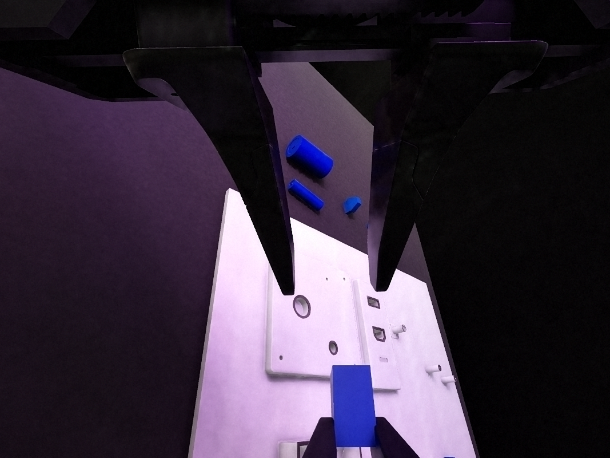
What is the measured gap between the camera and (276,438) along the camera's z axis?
0.208m

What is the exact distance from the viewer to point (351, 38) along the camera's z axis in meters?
0.088

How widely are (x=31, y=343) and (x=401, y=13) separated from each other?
0.704ft

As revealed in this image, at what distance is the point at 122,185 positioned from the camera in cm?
22.1

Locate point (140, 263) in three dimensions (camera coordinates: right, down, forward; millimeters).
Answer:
(-112, 24, 205)

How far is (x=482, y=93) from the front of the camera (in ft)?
0.241

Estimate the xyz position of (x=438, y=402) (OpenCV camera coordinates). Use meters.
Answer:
(0.170, 0.221, 0.367)

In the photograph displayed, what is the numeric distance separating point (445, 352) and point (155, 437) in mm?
409

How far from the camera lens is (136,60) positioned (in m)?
0.067

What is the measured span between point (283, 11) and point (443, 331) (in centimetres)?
52.1

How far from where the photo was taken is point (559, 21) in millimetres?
86

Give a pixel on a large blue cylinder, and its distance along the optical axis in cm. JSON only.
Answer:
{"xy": [295, 149], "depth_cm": 37.5}

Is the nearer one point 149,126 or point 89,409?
point 89,409

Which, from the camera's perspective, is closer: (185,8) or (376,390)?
(185,8)

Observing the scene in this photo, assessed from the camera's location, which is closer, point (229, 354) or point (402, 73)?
point (402, 73)

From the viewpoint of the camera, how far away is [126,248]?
0.667 ft

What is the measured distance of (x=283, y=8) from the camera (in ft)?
0.257

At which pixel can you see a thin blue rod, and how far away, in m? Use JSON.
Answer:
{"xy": [310, 200], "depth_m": 0.364}

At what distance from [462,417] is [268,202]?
1.506 feet
